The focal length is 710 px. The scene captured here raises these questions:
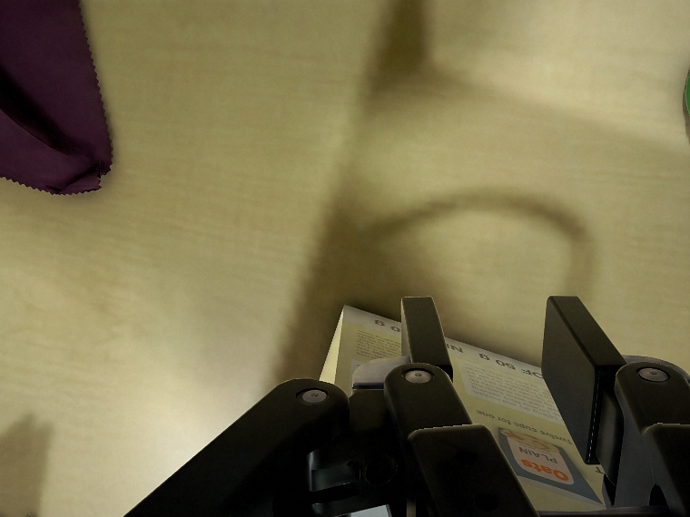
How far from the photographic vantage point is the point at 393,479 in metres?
0.12

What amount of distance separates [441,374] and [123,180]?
1.083 feet

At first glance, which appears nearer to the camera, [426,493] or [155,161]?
[426,493]

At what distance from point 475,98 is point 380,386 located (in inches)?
11.43

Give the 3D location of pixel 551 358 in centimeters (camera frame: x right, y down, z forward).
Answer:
(4.7, 2.3, 16.2)

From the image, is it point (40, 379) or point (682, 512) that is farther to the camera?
point (40, 379)

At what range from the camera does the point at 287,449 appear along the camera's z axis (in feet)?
0.35

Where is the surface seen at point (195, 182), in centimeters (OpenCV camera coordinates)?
(-8.7, -4.4, 41.1)

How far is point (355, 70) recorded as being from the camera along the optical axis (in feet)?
1.28

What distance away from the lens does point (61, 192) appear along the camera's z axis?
1.333 feet

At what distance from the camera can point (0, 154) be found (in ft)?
1.34

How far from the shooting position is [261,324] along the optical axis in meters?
0.43

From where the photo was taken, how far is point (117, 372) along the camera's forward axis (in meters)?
0.44

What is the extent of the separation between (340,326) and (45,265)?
0.608 ft

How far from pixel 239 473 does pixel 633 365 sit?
0.239ft

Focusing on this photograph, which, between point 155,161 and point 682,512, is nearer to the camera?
point 682,512

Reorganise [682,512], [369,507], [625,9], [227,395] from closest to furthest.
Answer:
[682,512]
[369,507]
[625,9]
[227,395]

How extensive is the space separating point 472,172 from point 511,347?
0.11m

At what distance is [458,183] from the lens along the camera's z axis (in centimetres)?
40.4

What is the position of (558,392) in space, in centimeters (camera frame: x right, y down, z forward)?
(4.7, 3.0, 15.6)

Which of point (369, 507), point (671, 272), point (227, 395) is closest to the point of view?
point (369, 507)

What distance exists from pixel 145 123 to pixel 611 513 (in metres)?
0.36

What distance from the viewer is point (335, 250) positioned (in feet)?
1.37
